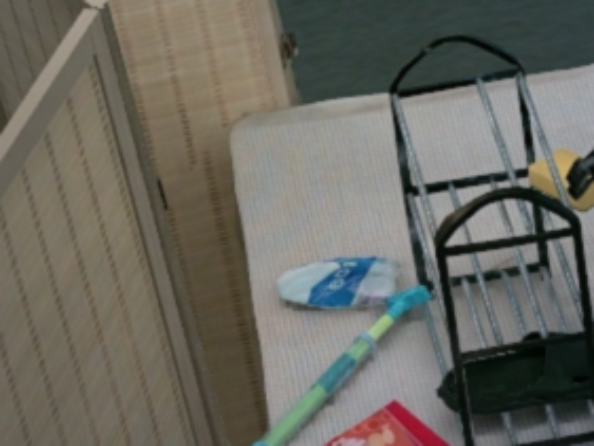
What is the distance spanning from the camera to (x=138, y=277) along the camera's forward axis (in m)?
3.018

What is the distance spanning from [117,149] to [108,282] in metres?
0.135

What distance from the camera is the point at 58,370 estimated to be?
2.823 meters

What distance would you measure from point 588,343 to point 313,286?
0.574m

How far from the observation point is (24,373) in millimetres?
2747

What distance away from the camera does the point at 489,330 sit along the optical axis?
13.398 feet

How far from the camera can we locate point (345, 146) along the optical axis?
4.560 meters

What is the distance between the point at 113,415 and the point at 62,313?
16.8 centimetres

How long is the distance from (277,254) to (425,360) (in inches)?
14.73

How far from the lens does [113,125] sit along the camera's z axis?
2947 millimetres

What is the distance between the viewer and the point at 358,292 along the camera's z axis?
13.672 ft

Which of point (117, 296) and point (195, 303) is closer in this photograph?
point (117, 296)

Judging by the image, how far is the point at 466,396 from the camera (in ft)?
12.316

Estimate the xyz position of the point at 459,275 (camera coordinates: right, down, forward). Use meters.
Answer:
(0.232, 0.075, 4.211)

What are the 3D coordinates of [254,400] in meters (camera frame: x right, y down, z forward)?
(-0.071, 0.298, 4.952)

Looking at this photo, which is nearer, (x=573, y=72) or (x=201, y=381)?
(x=201, y=381)

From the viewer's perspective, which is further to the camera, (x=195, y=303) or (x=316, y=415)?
(x=195, y=303)

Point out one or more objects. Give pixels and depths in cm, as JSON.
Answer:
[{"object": "shoe rack", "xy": [518, 191], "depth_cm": 360.9}]
